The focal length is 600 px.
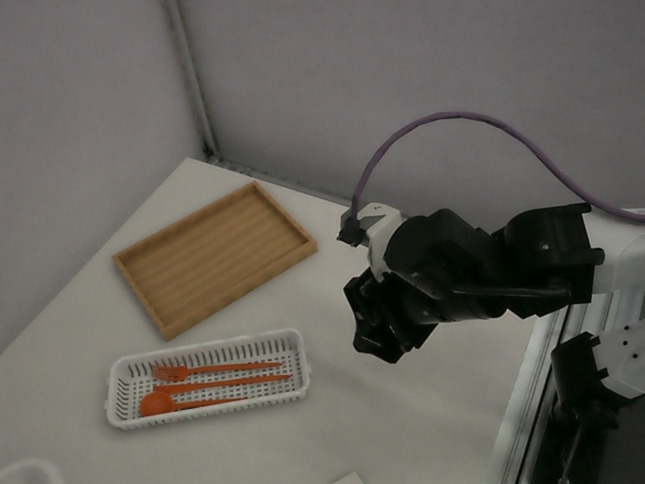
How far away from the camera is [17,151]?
2.705ft

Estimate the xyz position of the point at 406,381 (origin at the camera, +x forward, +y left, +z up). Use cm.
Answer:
(83.6, -11.7, -19.3)

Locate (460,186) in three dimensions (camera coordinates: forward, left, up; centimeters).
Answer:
(101.1, -23.1, 9.3)

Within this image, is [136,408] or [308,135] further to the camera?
[308,135]

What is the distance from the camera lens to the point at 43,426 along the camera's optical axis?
32.60 inches

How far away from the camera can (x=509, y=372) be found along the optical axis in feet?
2.739

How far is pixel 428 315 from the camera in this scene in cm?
59.5

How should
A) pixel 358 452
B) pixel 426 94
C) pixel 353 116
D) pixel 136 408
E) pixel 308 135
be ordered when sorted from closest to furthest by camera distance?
pixel 358 452 → pixel 136 408 → pixel 426 94 → pixel 353 116 → pixel 308 135

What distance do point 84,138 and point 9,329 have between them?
0.309m

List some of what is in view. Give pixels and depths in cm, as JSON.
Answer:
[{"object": "wooden tray", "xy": [222, 203], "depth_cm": 106.3}, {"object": "small white tray", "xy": [297, 343], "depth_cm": 86.5}, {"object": "orange knife", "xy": [179, 389], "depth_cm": 84.2}]

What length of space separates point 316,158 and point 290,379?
45.1cm

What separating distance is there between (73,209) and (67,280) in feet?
0.401

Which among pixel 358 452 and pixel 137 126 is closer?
pixel 358 452

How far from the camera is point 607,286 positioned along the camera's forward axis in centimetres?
50.9

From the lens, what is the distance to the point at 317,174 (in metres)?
1.162

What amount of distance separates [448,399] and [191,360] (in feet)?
1.209

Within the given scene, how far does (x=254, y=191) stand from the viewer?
1.092 meters

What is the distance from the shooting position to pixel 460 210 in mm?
1050
